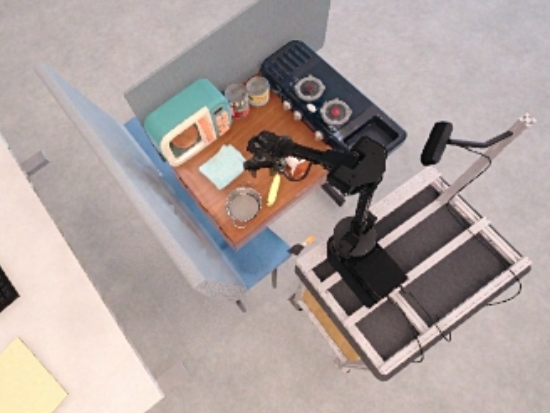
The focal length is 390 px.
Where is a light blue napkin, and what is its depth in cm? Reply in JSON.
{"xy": [220, 163], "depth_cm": 114.8}
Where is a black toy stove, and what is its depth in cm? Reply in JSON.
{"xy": [331, 99], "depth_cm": 112.8}
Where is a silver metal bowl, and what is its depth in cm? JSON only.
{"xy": [240, 203], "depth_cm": 110.7}
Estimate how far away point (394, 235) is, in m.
1.03
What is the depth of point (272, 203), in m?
1.10
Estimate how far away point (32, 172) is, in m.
2.04
